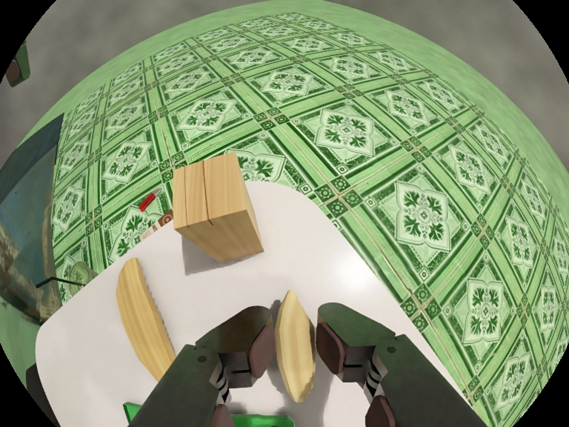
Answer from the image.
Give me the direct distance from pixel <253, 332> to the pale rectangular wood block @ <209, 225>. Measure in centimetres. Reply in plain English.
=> Roughly 7.0 centimetres in a straight line.
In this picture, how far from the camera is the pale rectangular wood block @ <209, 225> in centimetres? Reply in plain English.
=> That's 12.9 centimetres.
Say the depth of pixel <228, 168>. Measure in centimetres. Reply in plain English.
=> 13.7 centimetres.
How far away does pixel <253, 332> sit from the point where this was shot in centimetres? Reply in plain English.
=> Depth: 10.9 centimetres.
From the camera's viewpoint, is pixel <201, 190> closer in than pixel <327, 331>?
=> Nope
